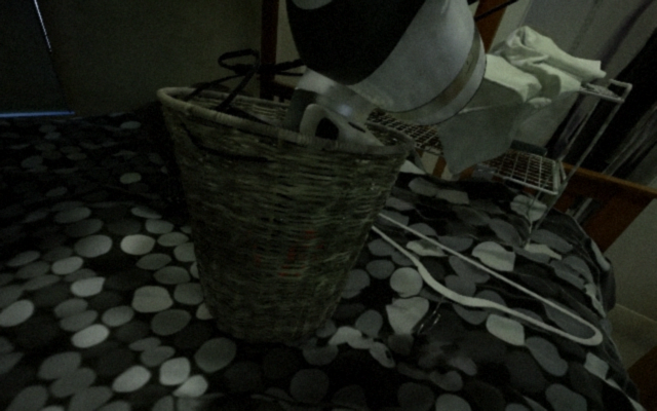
How far back from the lens is the wire shelf at pixel 606,95?
0.458 m.

Camera-wise, the white wire rack at pixel 545,213 or the wicker basket at pixel 235,299, which is closer?
The wicker basket.

At what distance from the camera does the spot at 73,382 appear?
0.250 m.

depth check: the spot at 284,373 vs the white clothes hanger at pixel 479,302, which is farther
The white clothes hanger at pixel 479,302.

How much more depth does the spot at 171,271 have than the spot at 100,305?
0.074 m.

